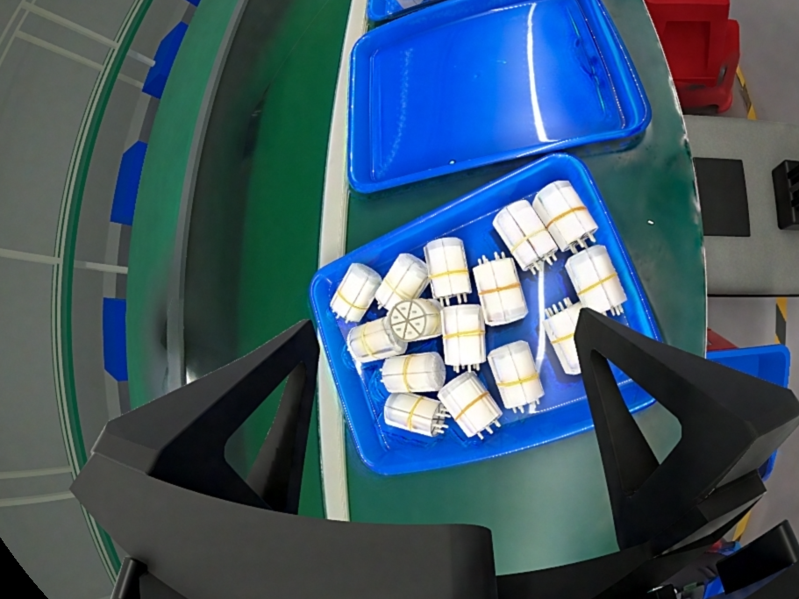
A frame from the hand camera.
[request] Am I, at my fingertips, closer than 50 cm to the point at (645, 328)?
[A] No
[B] Yes
[reply] B
[request] How far is the empty blue tray at (555, 23) in front of your fingers, counting only the gripper's forward direction?
[A] 35.5 cm
[B] 16.2 cm
[C] 24.0 cm
[reply] A
[request] How much should the hand move up or down, in its own frame, to line up with the empty blue tray at (555, 23)?
[A] 14.8 cm up
[B] 14.8 cm down
[reply] A
[request] Specify the displacement of the fingertips to the point at (605, 121), resolved along the gripper's left-right, up-down and forward-back axes.
[A] 17.6 cm right, then 3.9 cm up, then 25.9 cm forward
[B] 17.6 cm left, then 3.9 cm down, then 25.9 cm forward
[C] 17.6 cm left, then 3.9 cm up, then 25.9 cm forward
[D] 17.6 cm right, then 3.9 cm down, then 25.9 cm forward
[reply] A
[request] How far left/right, up/down and in/out from the fingertips is the point at (552, 360)?
[A] 11.0 cm right, then 16.5 cm up, then 13.7 cm forward
[B] 11.0 cm left, then 16.5 cm down, then 13.7 cm forward
[C] 11.0 cm left, then 16.5 cm up, then 13.7 cm forward
[D] 11.0 cm right, then 16.5 cm down, then 13.7 cm forward
[reply] D
[request] I'm aiming for the empty blue tray at (555, 23): left or right from here?
[A] right
[B] left
[reply] A
